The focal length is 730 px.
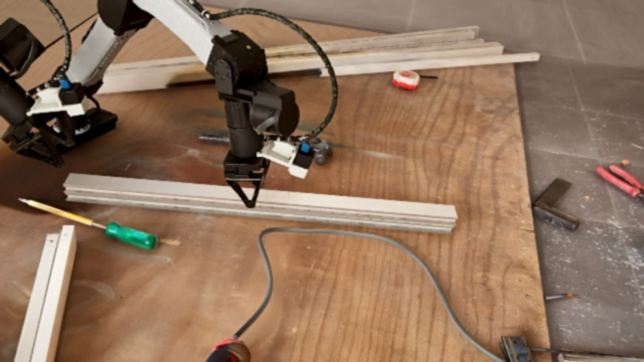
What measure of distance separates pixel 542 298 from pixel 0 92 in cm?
94.5

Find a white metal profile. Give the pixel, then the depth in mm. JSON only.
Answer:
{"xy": [43, 334], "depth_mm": 976}

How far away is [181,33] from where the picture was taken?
1.185 metres

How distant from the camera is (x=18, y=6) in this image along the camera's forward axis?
7.154 feet

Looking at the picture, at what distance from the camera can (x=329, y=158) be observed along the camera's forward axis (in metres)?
1.556

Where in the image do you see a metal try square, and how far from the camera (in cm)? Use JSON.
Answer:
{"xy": [539, 209], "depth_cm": 145.0}

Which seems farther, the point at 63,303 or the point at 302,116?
the point at 302,116

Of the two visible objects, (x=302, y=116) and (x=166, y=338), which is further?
(x=302, y=116)

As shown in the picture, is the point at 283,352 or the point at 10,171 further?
the point at 10,171

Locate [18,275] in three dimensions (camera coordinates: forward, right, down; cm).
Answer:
(114.0, -47.5, 14.7)

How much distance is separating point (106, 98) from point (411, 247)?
0.838m

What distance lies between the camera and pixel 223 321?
3.588ft

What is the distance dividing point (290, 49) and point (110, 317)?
1.072 metres

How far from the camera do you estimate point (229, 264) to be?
3.974 ft

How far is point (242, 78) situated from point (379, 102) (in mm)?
734

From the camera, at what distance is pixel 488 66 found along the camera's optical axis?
2112 millimetres

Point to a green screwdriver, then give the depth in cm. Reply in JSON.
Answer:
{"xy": [150, 239], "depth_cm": 120.9}

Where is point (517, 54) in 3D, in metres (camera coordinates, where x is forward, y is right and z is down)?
(2.168, 0.582, -0.376)

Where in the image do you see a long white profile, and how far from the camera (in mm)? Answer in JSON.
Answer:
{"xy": [37, 291], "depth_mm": 1048}

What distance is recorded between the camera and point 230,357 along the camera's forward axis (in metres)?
0.972

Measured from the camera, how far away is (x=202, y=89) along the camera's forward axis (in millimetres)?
1793
